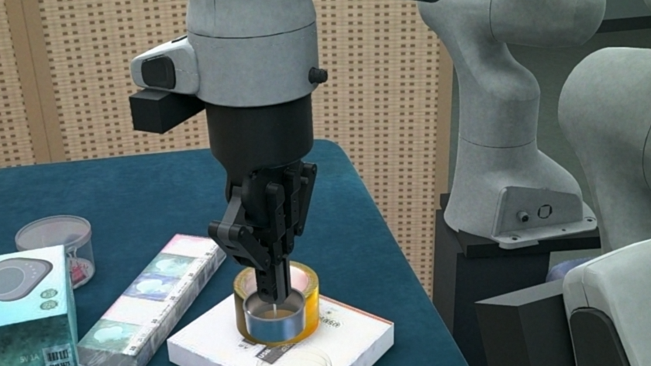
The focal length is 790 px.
Measured from the camera, the point at [17, 329] is 86.3 cm away.
Measured from the camera, the point at [475, 211] is 116.0 cm away.
Measured from the camera, the point at [128, 49] is 182.8 cm away.
Measured from the camera, the point at [392, 161] is 201.1 cm away.
Measured from the camera, the point at [382, 288] is 107.6 cm away.
Measured from the camera, the point at [105, 171] is 145.5 cm away.
The point at [105, 171] and the point at [128, 49] are 47.2 cm apart.
The distance between the lens and the point at [530, 25] is 102.1 cm.
